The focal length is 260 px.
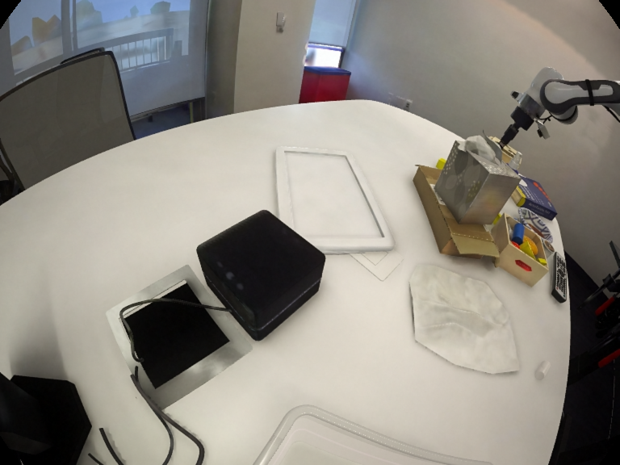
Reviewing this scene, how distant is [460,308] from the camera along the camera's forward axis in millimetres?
353

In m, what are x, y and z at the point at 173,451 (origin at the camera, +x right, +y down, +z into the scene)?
(-0.144, 0.232, 0.171)

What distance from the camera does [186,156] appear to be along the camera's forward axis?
1.795 ft

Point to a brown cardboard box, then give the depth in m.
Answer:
[482,245], 0.409 m

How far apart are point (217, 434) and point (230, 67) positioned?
83.67 inches

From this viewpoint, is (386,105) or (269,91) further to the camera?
(269,91)

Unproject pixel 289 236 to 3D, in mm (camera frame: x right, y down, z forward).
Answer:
(-26, 6, 318)

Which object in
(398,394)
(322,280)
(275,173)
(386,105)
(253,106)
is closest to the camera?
(398,394)

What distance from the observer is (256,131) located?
2.246 ft

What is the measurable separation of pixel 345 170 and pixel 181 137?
17.98 inches

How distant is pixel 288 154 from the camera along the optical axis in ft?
1.96

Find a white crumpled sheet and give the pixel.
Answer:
[464,312]

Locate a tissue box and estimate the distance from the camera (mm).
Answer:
(480, 169), 365 mm

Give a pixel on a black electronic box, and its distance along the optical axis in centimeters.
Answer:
(253, 254), 28.9 centimeters

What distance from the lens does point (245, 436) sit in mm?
204

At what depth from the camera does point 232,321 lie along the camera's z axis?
0.981 ft

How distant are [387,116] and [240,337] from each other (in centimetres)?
104.8

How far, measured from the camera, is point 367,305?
1.138 ft

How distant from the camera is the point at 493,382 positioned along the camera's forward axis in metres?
0.27

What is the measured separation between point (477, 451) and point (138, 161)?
84.9 cm

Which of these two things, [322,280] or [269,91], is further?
[269,91]
